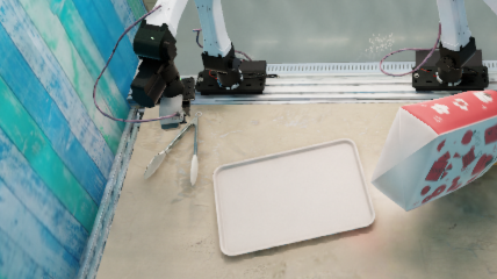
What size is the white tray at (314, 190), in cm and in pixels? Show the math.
True size: about 37.9 cm
Edges: (216, 213), (365, 180)
Apparent size = sqrt((365 - 216)^2 + (213 - 180)^2) = 153 px
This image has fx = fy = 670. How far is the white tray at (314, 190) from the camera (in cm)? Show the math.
Distance = focal length * true size / apparent size = 670 * 37.9 / 153 = 166.0 cm
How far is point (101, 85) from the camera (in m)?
1.787
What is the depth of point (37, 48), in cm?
148.6
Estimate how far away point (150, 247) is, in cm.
163.3
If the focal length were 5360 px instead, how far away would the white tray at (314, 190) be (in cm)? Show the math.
Distance = focal length * true size / apparent size = 5360 * 37.9 / 153 = 1327.7 cm
